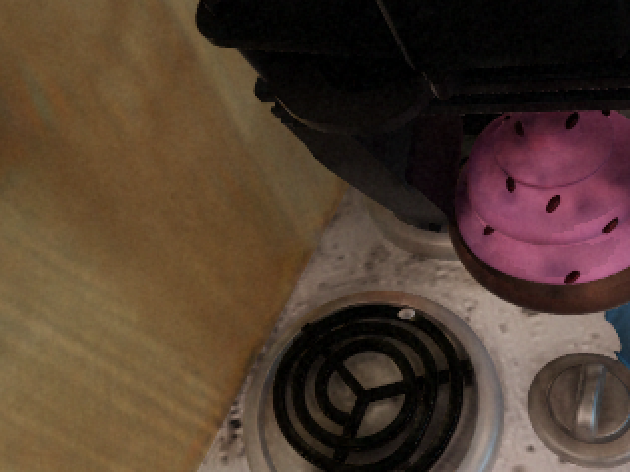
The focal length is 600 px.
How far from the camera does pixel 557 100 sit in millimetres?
92

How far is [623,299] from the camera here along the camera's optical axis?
0.382 ft

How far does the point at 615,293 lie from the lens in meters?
0.115

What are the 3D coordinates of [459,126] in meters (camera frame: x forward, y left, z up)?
(0.134, -0.033, 0.025)

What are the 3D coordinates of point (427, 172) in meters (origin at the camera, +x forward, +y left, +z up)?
(0.119, -0.023, 0.013)

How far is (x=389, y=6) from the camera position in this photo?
0.226ft

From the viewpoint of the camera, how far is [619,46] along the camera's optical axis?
0.220 ft

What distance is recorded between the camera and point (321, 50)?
86 millimetres

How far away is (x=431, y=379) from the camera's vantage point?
0.291 m

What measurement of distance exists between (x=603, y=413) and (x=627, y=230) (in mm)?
183

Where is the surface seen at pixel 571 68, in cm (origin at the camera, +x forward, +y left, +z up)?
(8.5, -3.8, 2.4)

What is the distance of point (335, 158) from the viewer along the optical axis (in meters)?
0.107

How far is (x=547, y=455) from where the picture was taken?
0.270 metres
